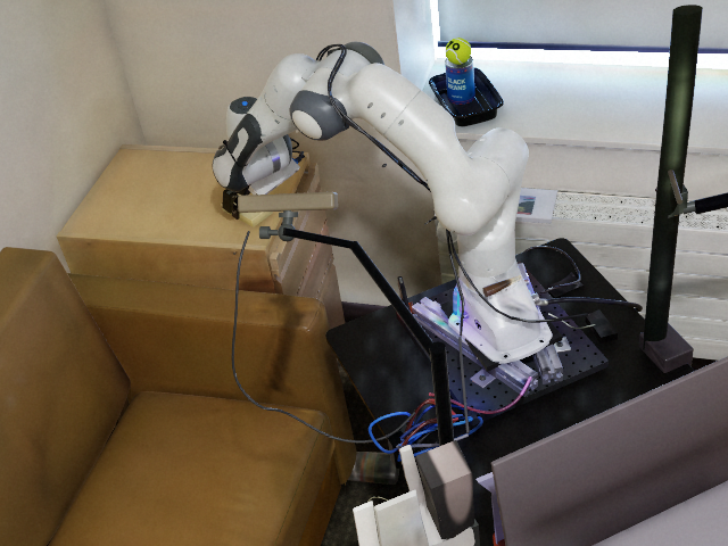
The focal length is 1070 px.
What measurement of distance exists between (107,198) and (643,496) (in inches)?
64.19

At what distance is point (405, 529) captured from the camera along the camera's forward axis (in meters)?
1.67

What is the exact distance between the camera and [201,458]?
244.4cm

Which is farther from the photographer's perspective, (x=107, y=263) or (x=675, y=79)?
(x=107, y=263)

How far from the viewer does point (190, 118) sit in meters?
2.96

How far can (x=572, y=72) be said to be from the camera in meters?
2.87

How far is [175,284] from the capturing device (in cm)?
253.7

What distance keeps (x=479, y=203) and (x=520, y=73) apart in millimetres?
1126

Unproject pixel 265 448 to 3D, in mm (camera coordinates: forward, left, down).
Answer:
(2448, 226, 403)

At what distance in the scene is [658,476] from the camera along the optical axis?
1694mm

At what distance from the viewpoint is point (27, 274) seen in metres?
2.36

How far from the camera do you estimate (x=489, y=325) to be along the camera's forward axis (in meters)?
2.07

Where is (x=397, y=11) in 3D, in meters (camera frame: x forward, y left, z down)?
(2.587, -0.081, -0.633)

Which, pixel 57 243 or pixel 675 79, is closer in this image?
pixel 675 79

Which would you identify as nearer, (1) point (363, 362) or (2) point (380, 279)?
(2) point (380, 279)

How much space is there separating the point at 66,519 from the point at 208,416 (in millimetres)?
394

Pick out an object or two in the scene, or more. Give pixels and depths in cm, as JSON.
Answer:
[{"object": "grey-brown box", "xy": [447, 487], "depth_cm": 165.9}, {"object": "blue sealed food tin", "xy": [465, 80], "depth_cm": 276.6}]

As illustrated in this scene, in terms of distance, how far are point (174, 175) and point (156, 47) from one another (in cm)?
34.7
